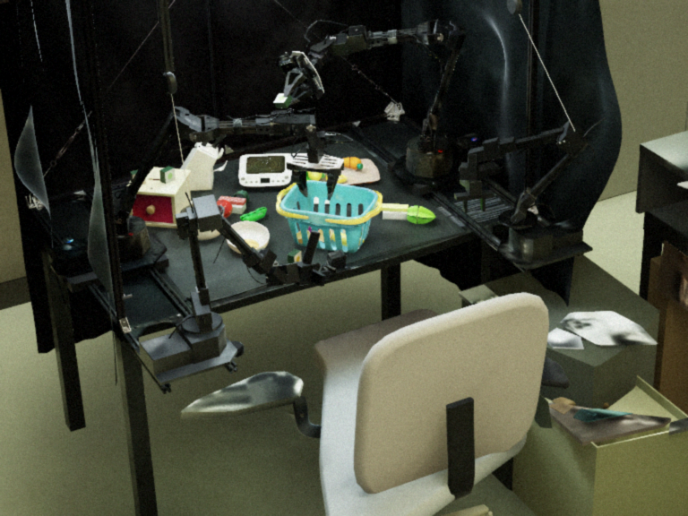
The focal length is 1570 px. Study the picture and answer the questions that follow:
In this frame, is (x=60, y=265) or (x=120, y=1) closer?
(x=60, y=265)

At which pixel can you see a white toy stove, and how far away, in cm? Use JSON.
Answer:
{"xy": [279, 176], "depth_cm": 452.8}

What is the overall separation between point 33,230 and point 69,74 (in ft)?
1.581

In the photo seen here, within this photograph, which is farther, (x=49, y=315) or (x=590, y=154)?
(x=49, y=315)

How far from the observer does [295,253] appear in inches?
162.70

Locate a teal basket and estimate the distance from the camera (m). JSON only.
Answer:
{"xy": [372, 204], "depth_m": 4.163}

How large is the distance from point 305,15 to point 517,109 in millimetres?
752

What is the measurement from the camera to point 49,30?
4268mm

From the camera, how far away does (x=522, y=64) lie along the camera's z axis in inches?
165.34

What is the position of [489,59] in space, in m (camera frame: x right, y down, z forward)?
(0.421, -0.574, 4.531)

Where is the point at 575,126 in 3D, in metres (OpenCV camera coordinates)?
(0.586, -0.332, 3.963)

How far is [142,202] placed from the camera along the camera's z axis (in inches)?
170.46

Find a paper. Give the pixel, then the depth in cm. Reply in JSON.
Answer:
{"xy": [575, 342], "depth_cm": 419.8}

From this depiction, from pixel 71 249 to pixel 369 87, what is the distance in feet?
3.979

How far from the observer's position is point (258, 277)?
4102mm

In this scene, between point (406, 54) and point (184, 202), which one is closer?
point (184, 202)

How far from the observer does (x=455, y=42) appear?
4.275 metres

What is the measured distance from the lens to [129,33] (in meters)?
4.385

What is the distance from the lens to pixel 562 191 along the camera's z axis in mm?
4263

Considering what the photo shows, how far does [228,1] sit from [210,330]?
120.3 cm
